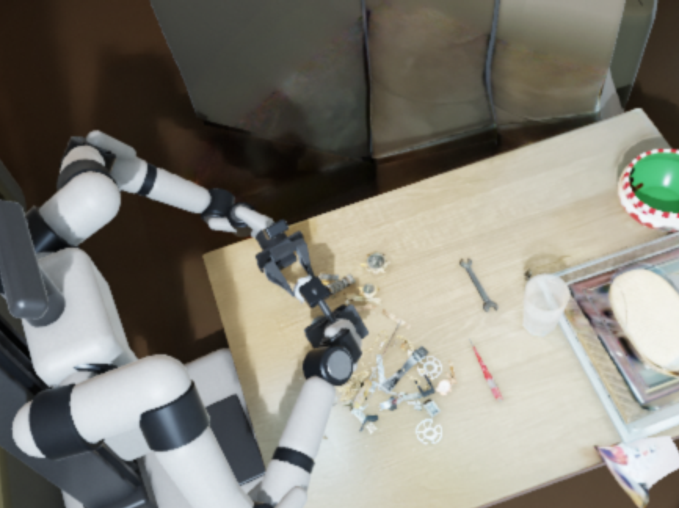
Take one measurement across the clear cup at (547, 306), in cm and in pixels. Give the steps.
Real size ~ 7.2 cm
Opposite edges: (523, 294), (561, 313)
Size in the image = sqrt((561 - 523)**2 + (313 - 294)**2) = 42 px
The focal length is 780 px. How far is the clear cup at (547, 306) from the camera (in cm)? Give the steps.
Depth = focal length * real size / size in the image = 780 * 7.2 / 42 = 133.7 cm
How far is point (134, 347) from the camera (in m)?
2.078
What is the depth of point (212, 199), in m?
1.572
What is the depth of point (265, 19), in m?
1.945
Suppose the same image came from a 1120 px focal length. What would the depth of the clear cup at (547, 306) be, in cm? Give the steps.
Depth = focal length * real size / size in the image = 1120 * 7.2 / 42 = 192.0 cm
